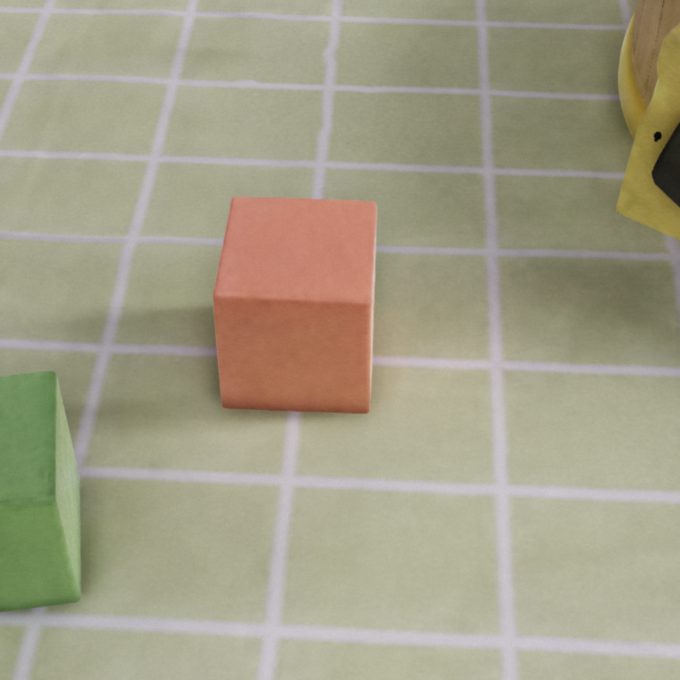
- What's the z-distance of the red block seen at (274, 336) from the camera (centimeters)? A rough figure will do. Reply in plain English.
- I'd say 29 cm.
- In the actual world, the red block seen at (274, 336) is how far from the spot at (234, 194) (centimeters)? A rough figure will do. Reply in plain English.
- roughly 9 cm
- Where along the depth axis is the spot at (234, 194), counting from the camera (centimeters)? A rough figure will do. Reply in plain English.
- Looks like 37 cm.
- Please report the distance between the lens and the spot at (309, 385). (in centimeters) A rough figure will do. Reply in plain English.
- Depth: 30 cm.
